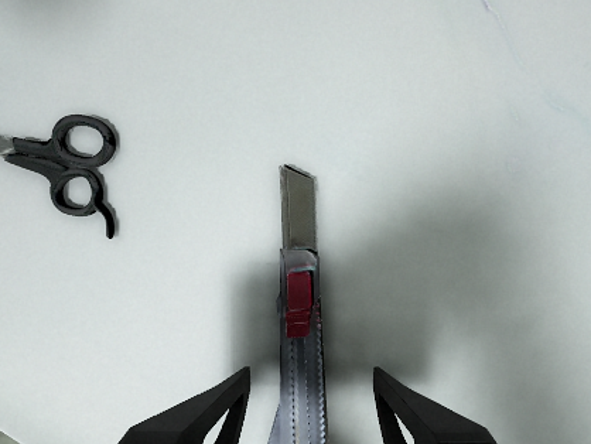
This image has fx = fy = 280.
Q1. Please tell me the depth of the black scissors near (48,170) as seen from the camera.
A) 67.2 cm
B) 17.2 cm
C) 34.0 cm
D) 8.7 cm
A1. B

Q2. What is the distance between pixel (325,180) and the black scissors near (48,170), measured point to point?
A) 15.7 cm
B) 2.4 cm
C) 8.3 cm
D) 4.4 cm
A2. A

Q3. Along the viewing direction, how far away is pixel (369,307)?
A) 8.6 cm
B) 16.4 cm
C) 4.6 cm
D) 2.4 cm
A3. B

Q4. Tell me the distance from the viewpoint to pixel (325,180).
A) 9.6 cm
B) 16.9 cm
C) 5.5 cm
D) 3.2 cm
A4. B

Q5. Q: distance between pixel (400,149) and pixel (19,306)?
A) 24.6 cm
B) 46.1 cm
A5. A

